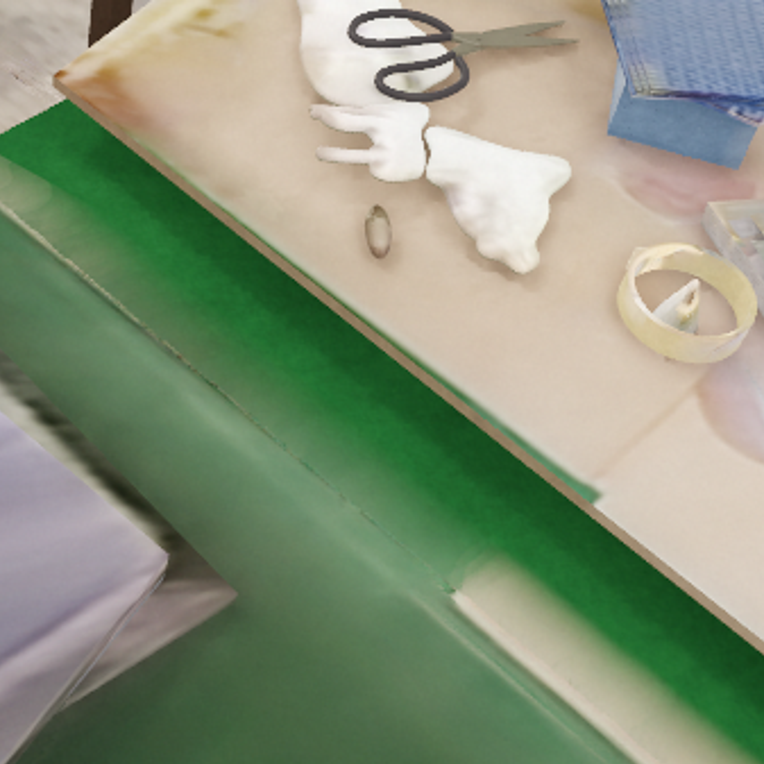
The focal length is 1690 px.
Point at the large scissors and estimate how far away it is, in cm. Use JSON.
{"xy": [497, 39], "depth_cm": 141.1}
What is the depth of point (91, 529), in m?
1.124
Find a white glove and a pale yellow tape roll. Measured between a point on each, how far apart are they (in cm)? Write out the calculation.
White glove: pixel (404, 121), depth ≈ 133.6 cm
Pale yellow tape roll: pixel (656, 334), depth ≈ 124.5 cm
Offset in the image plane ≈ 25.0 cm
Depth offset = 133.6 - 124.5 = 9.1 cm
Straight-line distance = √(offset in the image plane² + depth offset²) = √(25.0² + 9.1²) = 26.6 cm
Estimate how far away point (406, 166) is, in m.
1.300
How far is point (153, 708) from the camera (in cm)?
110.7
